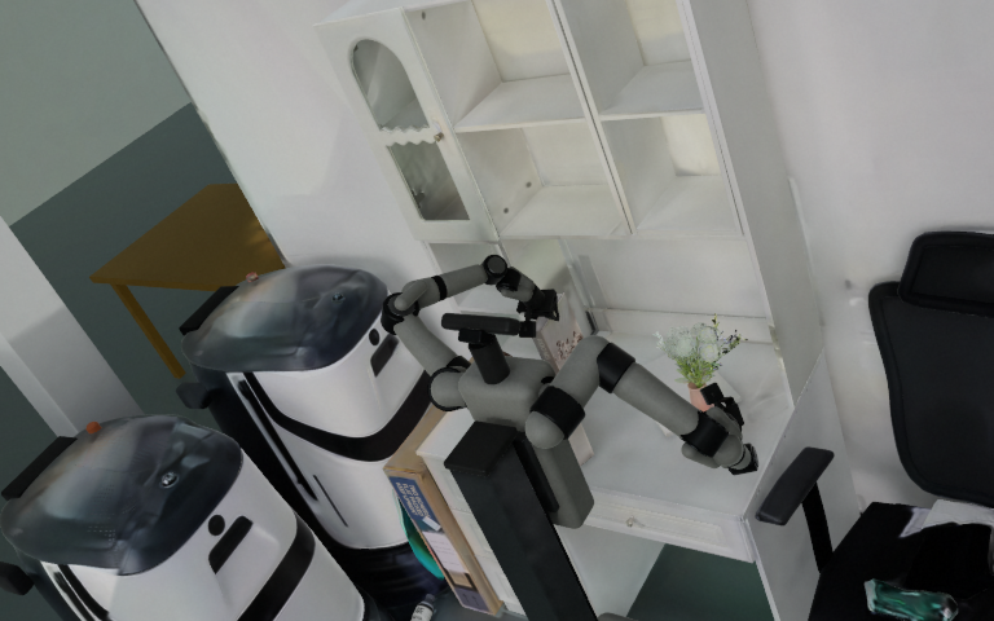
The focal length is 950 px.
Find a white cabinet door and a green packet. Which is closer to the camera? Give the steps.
White cabinet door: pixel (383, 87), depth ≈ 238.9 cm
Green packet: pixel (922, 607), depth ≈ 209.1 cm
Depths: 209.1 < 238.9
Closer to the camera: green packet
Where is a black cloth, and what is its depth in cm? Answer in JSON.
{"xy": [940, 554], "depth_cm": 217.2}
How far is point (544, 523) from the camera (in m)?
2.025
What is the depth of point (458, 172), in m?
2.429
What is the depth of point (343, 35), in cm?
233.7
